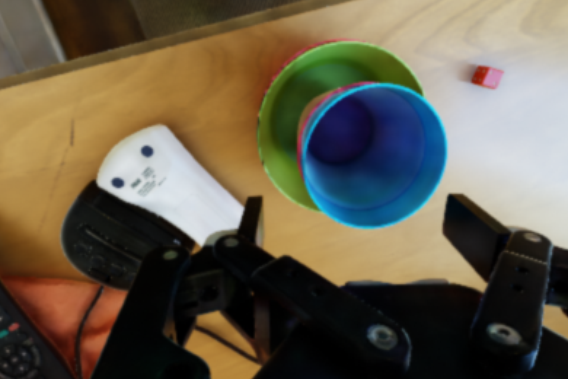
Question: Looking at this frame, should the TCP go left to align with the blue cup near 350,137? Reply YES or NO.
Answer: NO

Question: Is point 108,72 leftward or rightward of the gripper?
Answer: left

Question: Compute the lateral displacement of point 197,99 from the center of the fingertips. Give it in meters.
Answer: 0.102 meters to the left

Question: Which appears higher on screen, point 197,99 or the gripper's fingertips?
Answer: point 197,99

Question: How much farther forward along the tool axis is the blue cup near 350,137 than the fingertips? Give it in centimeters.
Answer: approx. 8.7 centimeters

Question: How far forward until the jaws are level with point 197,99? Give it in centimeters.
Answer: approx. 11.6 centimeters

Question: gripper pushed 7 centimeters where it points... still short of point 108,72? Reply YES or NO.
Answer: YES

